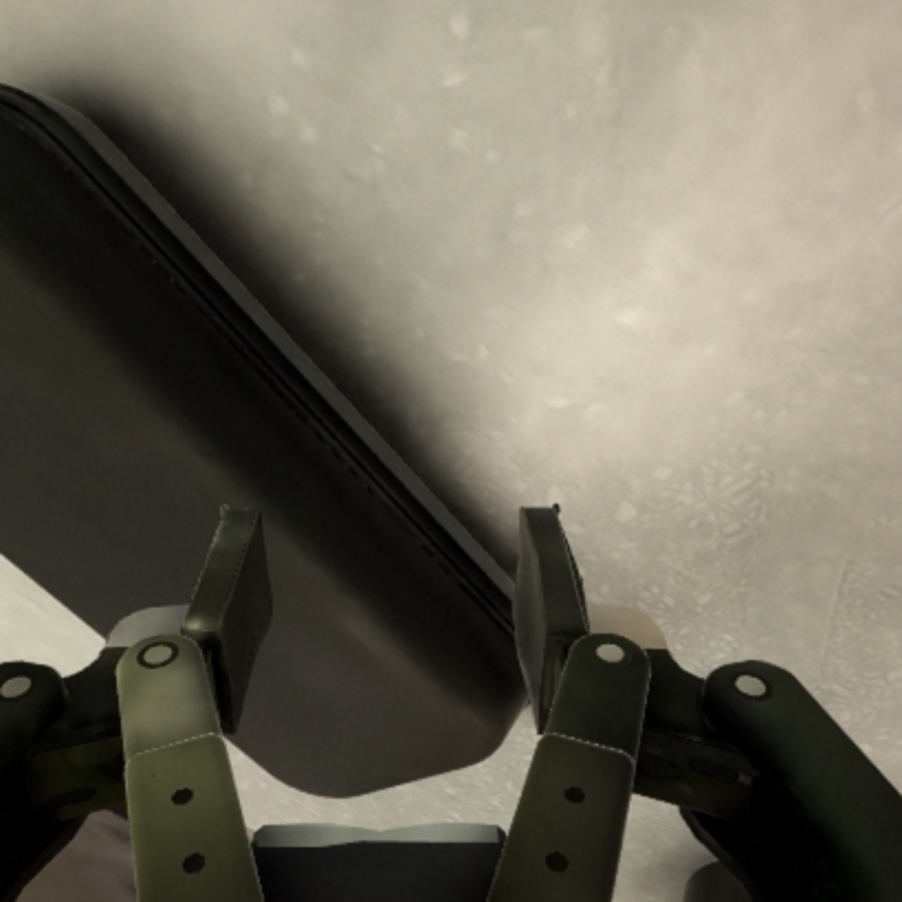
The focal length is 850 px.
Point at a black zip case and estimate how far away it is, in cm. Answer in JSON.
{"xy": [73, 355], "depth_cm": 18.9}
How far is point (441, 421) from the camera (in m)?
0.250
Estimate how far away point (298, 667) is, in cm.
23.8
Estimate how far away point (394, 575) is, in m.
0.224
